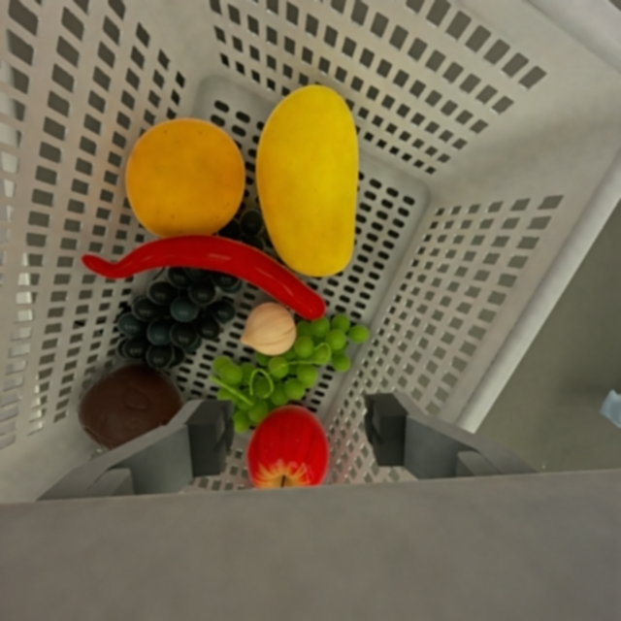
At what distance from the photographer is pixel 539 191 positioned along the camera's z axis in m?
0.121

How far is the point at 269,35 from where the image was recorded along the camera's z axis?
0.543 feet

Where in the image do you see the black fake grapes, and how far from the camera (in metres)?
(155, 350), 0.173 metres

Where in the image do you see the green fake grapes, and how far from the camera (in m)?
(246, 414), 0.201 m

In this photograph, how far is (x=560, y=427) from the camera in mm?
273

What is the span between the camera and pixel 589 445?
0.284m

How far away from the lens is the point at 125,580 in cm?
2.6

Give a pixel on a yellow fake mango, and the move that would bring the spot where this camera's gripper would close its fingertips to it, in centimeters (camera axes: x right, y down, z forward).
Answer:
[297,167], offset (-0.3, -11.9, 3.9)

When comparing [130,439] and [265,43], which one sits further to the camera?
[130,439]

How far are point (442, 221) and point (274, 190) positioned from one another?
0.125 metres

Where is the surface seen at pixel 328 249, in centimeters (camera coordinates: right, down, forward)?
(1.2, -3.9, 14.9)

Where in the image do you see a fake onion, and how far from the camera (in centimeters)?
(277, 323), 16.8 centimeters

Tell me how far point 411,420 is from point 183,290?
17.8cm

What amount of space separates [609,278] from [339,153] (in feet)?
1.007

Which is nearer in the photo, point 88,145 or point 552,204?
point 88,145

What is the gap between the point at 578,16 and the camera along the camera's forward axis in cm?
8.4

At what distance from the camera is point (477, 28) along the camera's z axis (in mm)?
175

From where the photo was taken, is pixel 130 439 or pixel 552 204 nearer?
pixel 130 439

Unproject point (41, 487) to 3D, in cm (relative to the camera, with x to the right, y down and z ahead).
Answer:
(-17.6, 11.6, 15.2)

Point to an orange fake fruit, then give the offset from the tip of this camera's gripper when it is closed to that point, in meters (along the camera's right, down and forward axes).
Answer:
(165,198), offset (-0.073, -0.099, 0.033)

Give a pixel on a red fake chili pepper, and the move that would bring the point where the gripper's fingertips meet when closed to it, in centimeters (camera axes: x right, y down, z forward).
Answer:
(139, 258), offset (-9.0, -6.8, 3.8)

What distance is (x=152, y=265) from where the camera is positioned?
0.133m

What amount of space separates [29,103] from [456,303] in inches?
8.92
